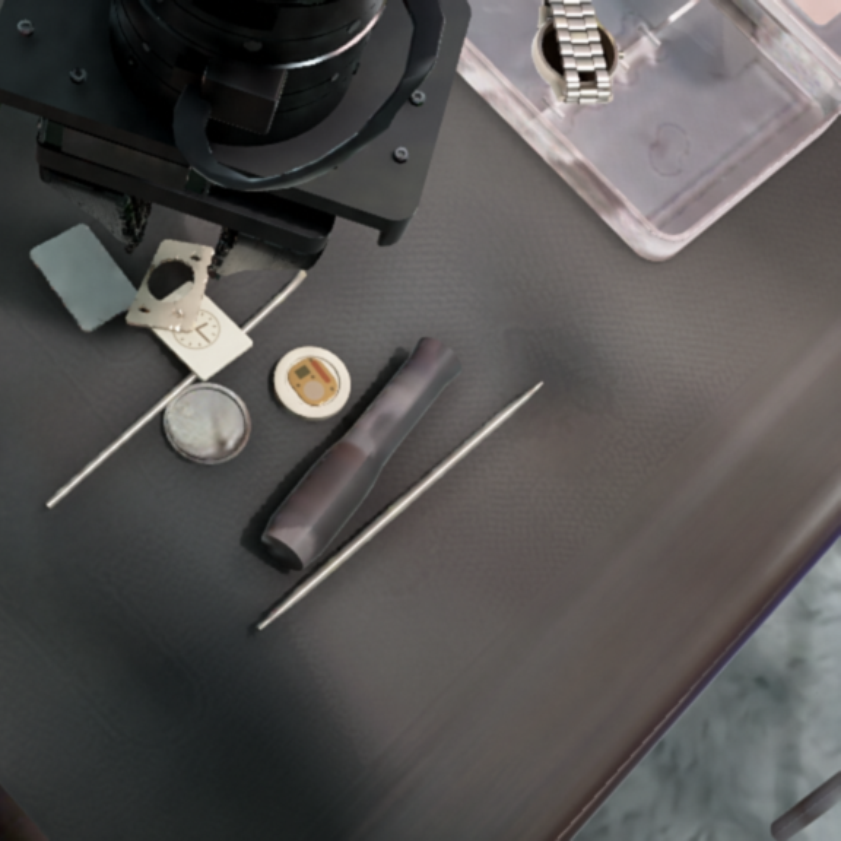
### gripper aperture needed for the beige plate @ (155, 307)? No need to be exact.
approximately 2 cm

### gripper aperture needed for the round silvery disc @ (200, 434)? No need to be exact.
approximately 2 cm

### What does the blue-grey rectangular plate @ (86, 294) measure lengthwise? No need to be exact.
approximately 3 cm

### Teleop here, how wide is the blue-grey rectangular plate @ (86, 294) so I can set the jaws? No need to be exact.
approximately 2 cm

